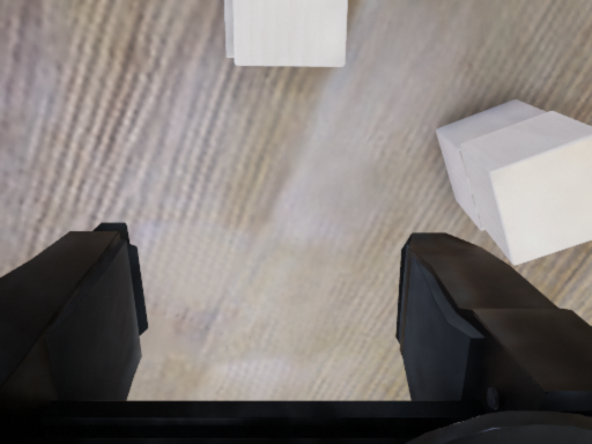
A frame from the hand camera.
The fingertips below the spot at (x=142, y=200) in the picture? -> Yes.
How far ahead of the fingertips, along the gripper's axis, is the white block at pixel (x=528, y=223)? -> Ignoring sideways offset, the white block at pixel (x=528, y=223) is ahead of the fingertips along the gripper's pointing direction by 4 cm.
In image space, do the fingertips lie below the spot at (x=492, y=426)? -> No.
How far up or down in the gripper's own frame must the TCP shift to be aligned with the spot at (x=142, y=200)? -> The up/down move of the end effector in its own frame that lines it up with the spot at (x=142, y=200) is 2 cm down.
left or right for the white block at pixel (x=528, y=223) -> From the hand's current position, the white block at pixel (x=528, y=223) is to the right.
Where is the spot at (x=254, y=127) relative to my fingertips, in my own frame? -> Seen from the gripper's frame, the fingertips reach the spot at (x=254, y=127) by moving 1 cm left, 1 cm up and 10 cm forward.
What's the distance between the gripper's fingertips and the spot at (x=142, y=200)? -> The distance from the fingertips to the spot at (x=142, y=200) is 11 cm.
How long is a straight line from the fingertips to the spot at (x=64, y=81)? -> The Euclidean distance from the gripper fingertips to the spot at (x=64, y=81) is 13 cm.
